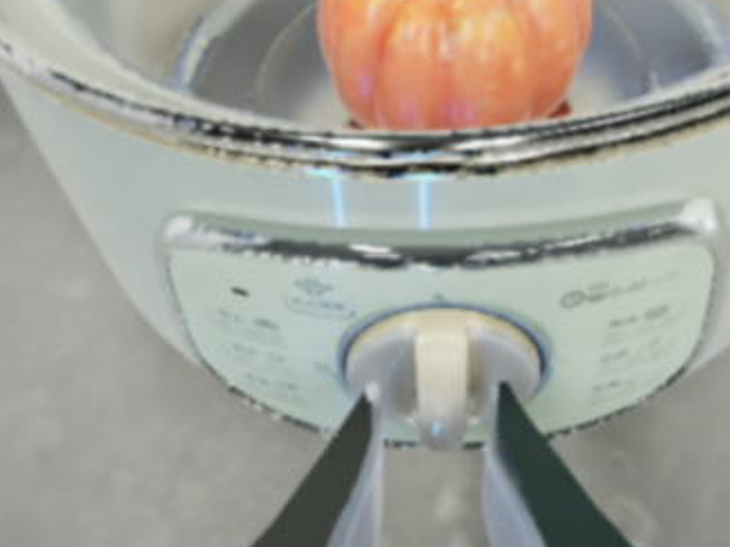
From the lens, point <237, 418> is about two hundred forty millimetres away.
The camera is separated from point <590, 487> by two hundred thirteen millimetres.
The estimated depth of point <177, 117> from the camera is one hundred fourteen millimetres.
Comparing point <463, 536> with point <72, 85>, the object at greater depth is point <463, 536>.
The range from the camera to point <7, 447> is two hundred forty-five millimetres.
The estimated depth of point <262, 224> from the camera is one hundred thirty millimetres.
